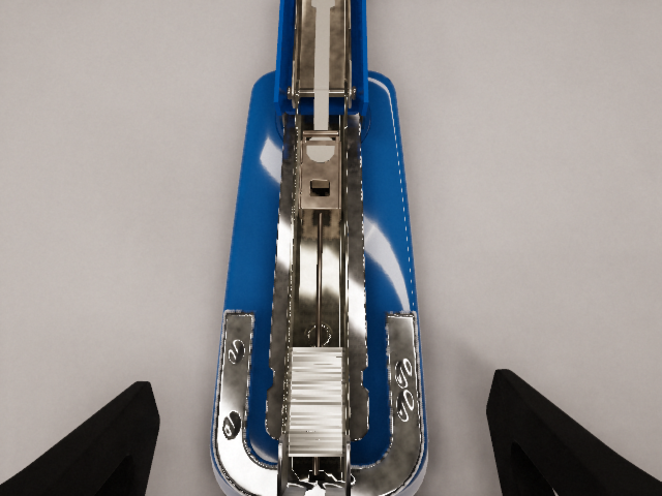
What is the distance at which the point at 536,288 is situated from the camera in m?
0.149

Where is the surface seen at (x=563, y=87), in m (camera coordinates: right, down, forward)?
(0.083, -0.058, 0.172)

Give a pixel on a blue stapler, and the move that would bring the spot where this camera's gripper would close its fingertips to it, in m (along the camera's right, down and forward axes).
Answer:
[302, 220], offset (-0.006, -0.041, 0.023)

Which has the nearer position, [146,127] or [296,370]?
[296,370]

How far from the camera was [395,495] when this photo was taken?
122mm

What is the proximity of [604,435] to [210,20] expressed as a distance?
0.631 feet

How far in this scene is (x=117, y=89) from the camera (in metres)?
0.173

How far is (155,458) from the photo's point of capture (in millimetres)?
135

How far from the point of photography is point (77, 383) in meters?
0.141

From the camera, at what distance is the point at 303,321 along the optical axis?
121 millimetres

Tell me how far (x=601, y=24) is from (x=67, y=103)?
19.9cm

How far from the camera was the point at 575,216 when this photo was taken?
0.513 ft

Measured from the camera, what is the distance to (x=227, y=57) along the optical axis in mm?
177

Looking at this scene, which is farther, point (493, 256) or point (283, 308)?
point (493, 256)

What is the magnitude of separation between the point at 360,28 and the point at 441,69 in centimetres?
4.1

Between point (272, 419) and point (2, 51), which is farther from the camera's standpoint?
point (2, 51)

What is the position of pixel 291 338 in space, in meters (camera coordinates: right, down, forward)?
(-0.010, 0.022, 0.115)

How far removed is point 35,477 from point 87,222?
10.1 cm
